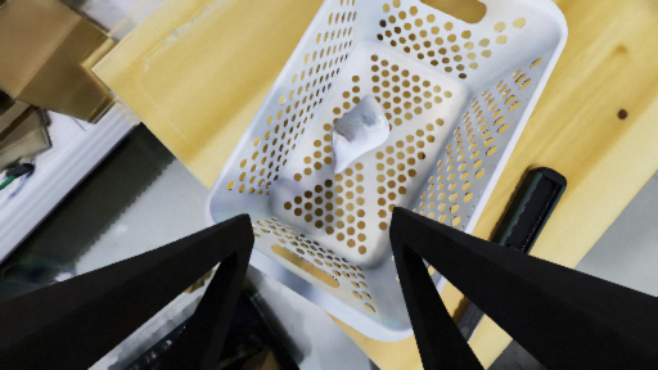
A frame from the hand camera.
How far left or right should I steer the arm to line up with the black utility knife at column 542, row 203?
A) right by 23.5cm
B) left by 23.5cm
A
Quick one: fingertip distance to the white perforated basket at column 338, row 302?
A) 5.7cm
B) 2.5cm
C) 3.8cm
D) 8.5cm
D
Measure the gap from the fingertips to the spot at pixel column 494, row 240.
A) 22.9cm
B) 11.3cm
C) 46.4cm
A
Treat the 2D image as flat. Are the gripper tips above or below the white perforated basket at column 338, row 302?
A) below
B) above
B
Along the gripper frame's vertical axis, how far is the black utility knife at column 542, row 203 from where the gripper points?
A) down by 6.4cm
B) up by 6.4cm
A
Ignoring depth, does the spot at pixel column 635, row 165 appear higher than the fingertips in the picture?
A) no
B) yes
B
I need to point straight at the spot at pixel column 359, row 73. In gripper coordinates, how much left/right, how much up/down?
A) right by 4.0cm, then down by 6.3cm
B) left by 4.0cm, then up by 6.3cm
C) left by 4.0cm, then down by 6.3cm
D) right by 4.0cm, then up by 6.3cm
D
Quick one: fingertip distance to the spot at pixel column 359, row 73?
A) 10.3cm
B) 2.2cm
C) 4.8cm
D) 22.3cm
D
